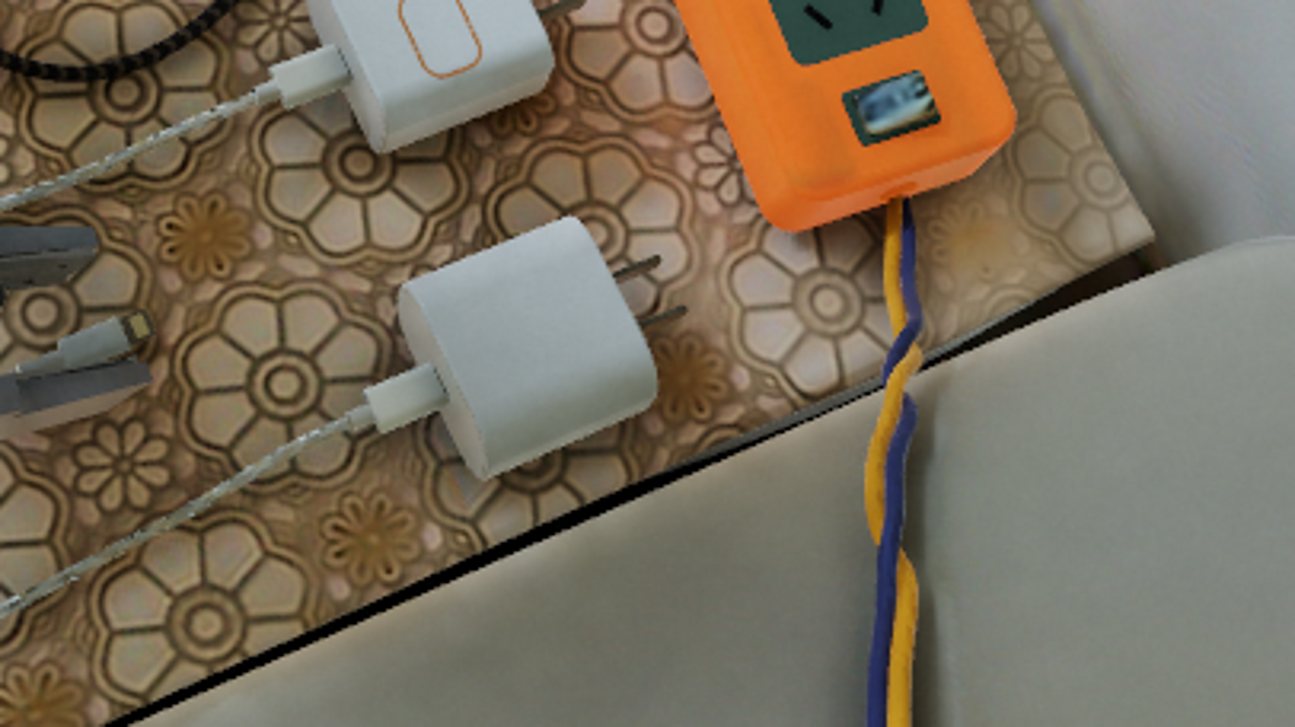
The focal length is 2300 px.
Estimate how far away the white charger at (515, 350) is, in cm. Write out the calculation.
Actual span: about 6.4 cm
Opposite edges: (348, 423), (624, 303)
Span in pixels = sqrt((624 - 348)^2 + (423 - 303)^2) = 301 px
Depth = focal length * actual span / span in pixels = 2300 * 6.4 / 301 = 48.9 cm
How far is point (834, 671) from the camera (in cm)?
38.5
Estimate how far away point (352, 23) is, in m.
0.504
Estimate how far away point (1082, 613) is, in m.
0.388
